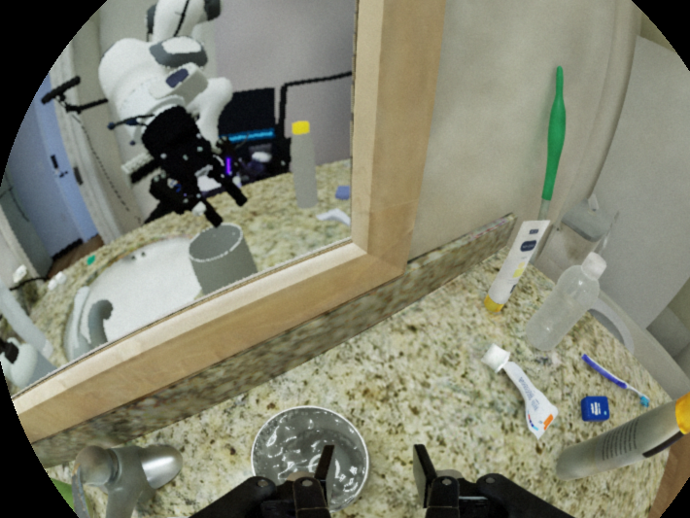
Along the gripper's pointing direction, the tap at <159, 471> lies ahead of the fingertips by 4 centimeters.
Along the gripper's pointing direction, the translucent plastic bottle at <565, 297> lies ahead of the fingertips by 12 centimeters.
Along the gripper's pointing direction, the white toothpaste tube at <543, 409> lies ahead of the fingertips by 13 centimeters.
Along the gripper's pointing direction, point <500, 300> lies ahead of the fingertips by 21 centimeters.
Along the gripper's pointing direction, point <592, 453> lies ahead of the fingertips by 3 centimeters.
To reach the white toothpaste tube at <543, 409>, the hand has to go right.
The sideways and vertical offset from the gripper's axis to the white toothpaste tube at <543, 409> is 22 centimeters to the right and 5 centimeters down.
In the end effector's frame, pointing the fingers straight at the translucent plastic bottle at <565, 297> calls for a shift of 24 centimeters to the right and 10 centimeters up.
